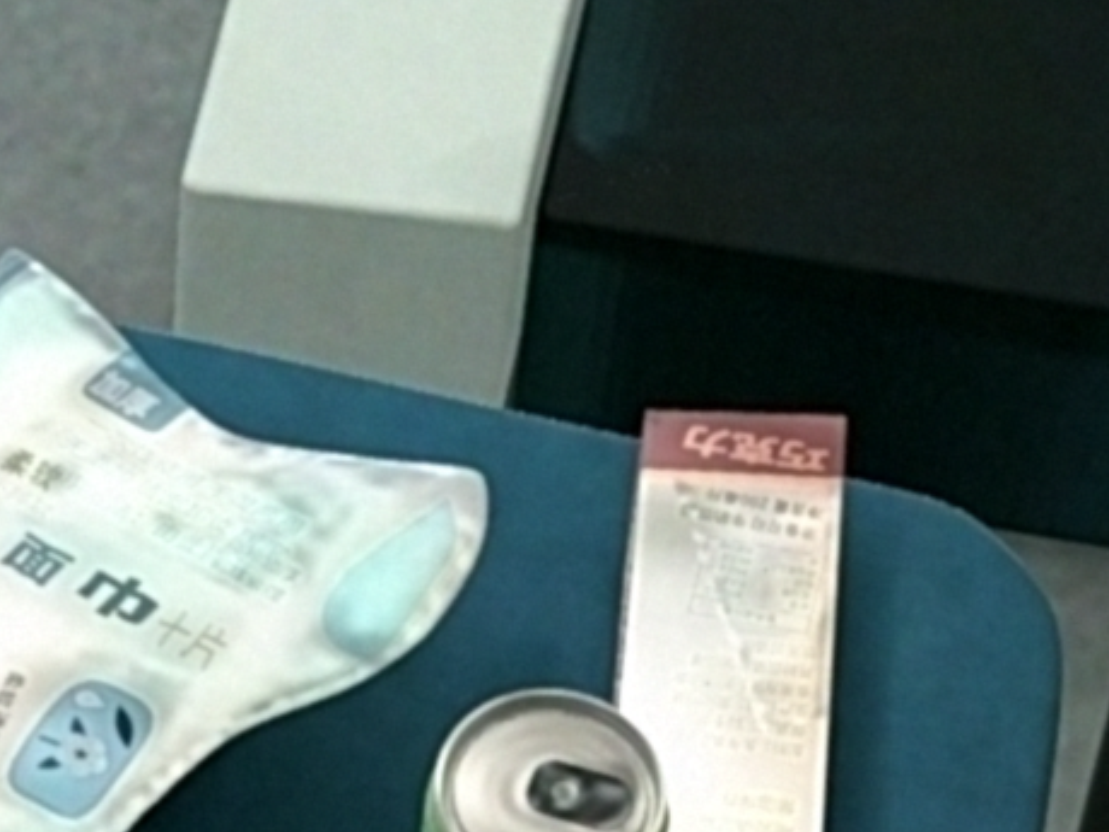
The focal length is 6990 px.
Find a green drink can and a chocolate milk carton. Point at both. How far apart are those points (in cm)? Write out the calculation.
Green drink can: pixel (582, 806), depth: about 160.6 cm
Chocolate milk carton: pixel (712, 695), depth: about 173.8 cm
Offset in the image plane: about 5.1 cm
Depth offset = 173.8 - 160.6 = 13.2 cm
Distance = sqrt(offset in the image plane^2 + depth offset^2) = sqrt(5.1^2 + 13.2^2) = 14.2 cm
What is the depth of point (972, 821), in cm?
177.3
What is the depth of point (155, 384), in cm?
176.6
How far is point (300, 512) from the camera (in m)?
1.726
